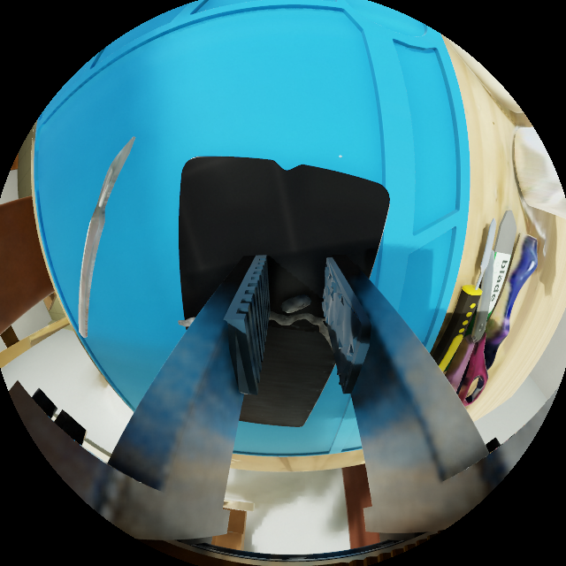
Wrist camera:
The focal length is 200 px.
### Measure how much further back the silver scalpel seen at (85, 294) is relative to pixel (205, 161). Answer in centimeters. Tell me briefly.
Estimated 2.6 cm.

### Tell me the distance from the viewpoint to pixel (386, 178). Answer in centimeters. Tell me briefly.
6.0 cm.

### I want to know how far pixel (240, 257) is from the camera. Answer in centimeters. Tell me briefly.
Looks like 7.4 cm.

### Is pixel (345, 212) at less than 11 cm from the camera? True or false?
true

